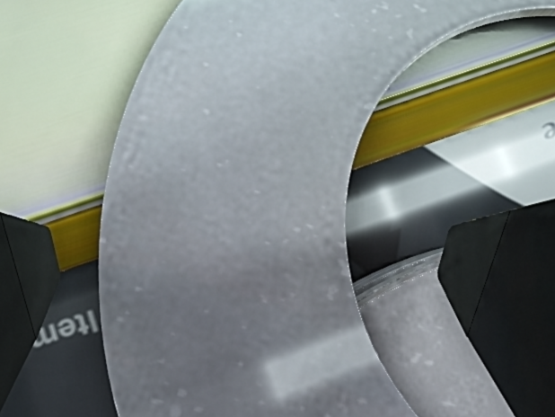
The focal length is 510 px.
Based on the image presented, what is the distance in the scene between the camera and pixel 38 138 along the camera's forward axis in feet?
0.364

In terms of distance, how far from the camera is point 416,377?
104 millimetres

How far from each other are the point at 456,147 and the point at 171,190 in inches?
2.77

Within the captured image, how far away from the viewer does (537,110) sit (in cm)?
12.9

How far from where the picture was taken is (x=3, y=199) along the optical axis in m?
0.109

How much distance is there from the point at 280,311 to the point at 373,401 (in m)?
0.023

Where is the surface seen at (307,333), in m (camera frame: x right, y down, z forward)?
(0.005, 0.023, 0.097)

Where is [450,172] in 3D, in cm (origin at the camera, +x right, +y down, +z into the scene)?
(4.1, -0.9, 12.5)

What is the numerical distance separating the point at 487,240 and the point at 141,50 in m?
0.084

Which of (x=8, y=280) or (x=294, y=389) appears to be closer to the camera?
(x=8, y=280)

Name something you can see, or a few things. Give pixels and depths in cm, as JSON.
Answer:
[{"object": "white ring", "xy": [215, 232], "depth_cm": 9.8}]

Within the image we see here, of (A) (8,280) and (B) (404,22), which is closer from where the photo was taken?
(A) (8,280)

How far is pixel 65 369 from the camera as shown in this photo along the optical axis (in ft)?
0.365

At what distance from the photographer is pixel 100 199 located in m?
0.113

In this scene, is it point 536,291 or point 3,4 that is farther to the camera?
point 3,4

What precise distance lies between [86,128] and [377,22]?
70mm

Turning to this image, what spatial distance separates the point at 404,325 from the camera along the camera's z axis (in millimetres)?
104

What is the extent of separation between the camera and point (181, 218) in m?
0.098
